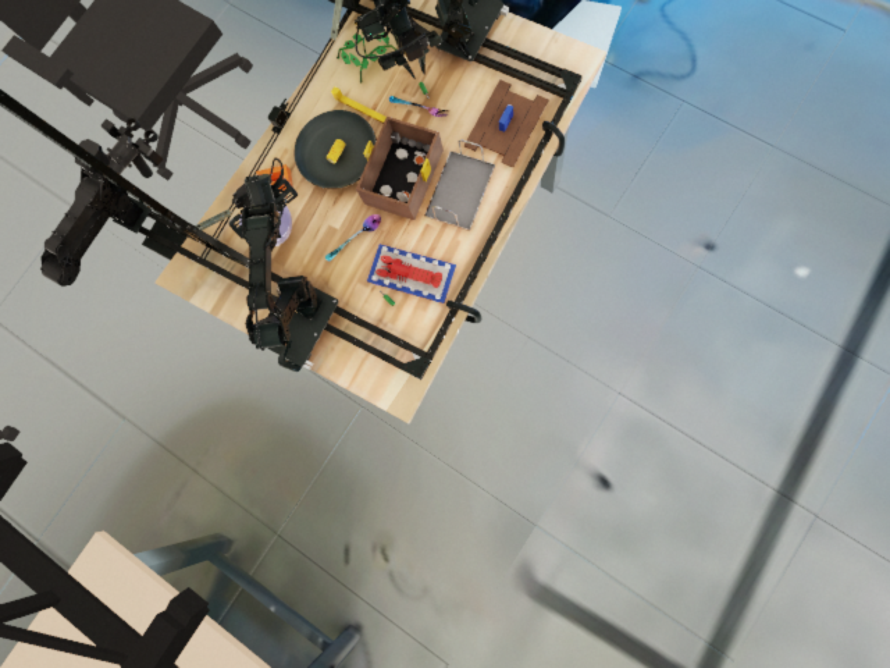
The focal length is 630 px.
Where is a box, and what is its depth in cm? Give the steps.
Position in the image: (392, 131)
Edges: (383, 211), (413, 123)
Apparent span = √((413 - 383)² + (211 - 123)²) = 93 px
Actual span ≈ 25.5 cm
Depth = focal length · actual span / apparent span = 630 · 25.5 / 93 = 172.7 cm
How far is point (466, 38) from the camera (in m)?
1.860
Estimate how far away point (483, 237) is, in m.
1.790
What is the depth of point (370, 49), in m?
1.946
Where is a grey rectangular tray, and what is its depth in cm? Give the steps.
Position in the image: (460, 183)
Edges: (440, 176), (483, 193)
Apparent span = √((483 - 440)² + (193 - 176)²) = 46 px
Actual span ≈ 13.7 cm
Depth = focal length · actual span / apparent span = 630 · 13.7 / 46 = 187.6 cm
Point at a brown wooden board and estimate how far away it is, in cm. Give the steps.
Position in the image: (508, 107)
Edges: (484, 109), (531, 134)
Apparent span = √((531 - 484)² + (134 - 109)²) = 53 px
Actual span ≈ 16.0 cm
Depth = focal length · actual span / apparent span = 630 · 16.0 / 53 = 190.2 cm
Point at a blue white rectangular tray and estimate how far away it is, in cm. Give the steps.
Position in the image: (433, 265)
Edges: (372, 262), (450, 284)
Apparent span = √((450 - 372)² + (284 - 262)²) = 81 px
Actual span ≈ 23.3 cm
Depth = focal length · actual span / apparent span = 630 · 23.3 / 81 = 181.2 cm
